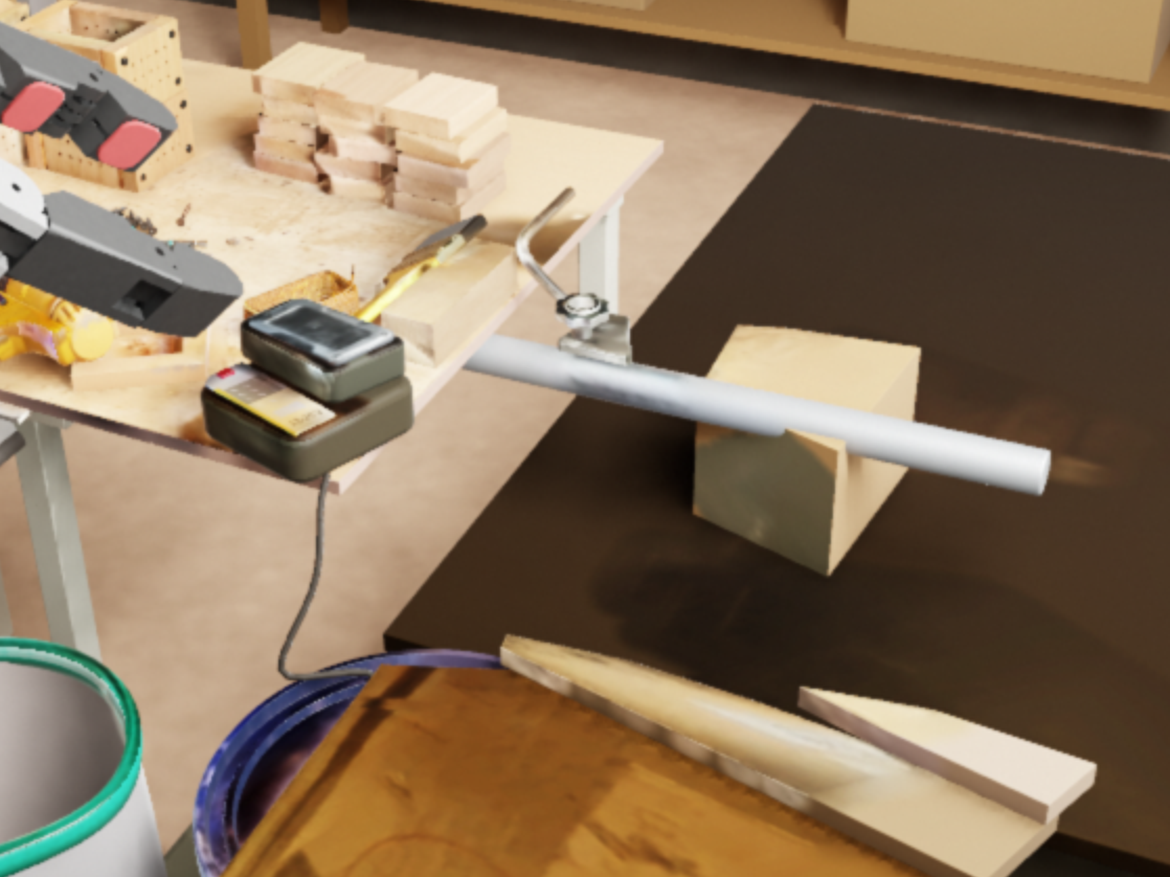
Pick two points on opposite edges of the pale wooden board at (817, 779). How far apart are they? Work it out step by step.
True size ≈ 37.5 cm
Edge pixels: (500, 658), (1025, 859)
Apparent size = √((1025 − 500)² + (859 − 658)²) = 562 px
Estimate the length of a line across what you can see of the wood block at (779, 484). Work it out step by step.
True size ≈ 15.0 cm
Edge pixels: (695, 449), (868, 522)
Apparent size = √((868 − 695)² + (522 − 449)²) = 188 px
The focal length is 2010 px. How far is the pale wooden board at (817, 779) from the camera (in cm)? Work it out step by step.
Depth = focal length × true size / apparent size = 2010 × 37.5 / 562 = 134.1 cm
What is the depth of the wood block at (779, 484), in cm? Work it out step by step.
Depth = focal length × true size / apparent size = 2010 × 15.0 / 188 = 160.4 cm
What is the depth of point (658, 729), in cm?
133.2
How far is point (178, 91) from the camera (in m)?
1.842
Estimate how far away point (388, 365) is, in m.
1.450
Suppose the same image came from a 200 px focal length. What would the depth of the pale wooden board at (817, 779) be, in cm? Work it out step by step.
Depth = focal length × true size / apparent size = 200 × 37.5 / 562 = 13.3 cm
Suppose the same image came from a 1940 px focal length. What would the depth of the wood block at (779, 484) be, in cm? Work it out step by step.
Depth = focal length × true size / apparent size = 1940 × 15.0 / 188 = 154.8 cm
